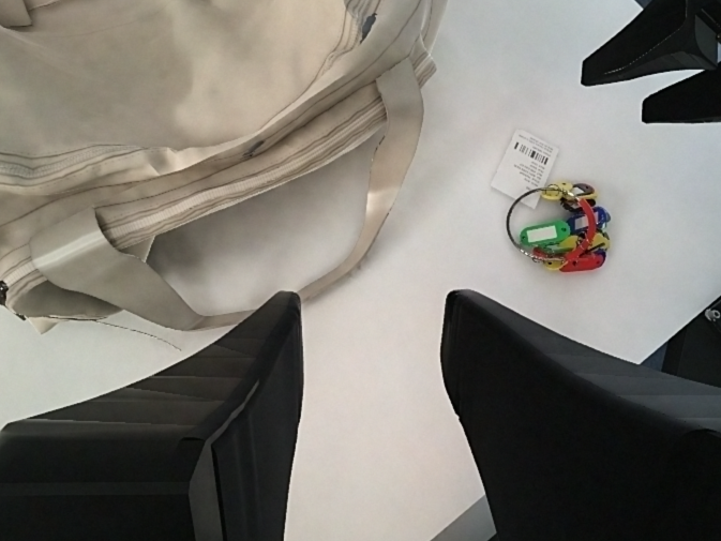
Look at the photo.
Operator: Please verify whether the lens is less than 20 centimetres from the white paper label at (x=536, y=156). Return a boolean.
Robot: false
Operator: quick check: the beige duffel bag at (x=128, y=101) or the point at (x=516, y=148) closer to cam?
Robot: the beige duffel bag at (x=128, y=101)
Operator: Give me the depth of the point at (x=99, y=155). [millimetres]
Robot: 229 millimetres
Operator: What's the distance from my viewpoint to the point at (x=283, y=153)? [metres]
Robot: 0.276 metres
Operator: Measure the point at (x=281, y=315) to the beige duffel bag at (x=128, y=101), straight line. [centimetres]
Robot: 29.3 centimetres
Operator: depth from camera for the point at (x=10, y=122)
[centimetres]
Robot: 22.7 centimetres
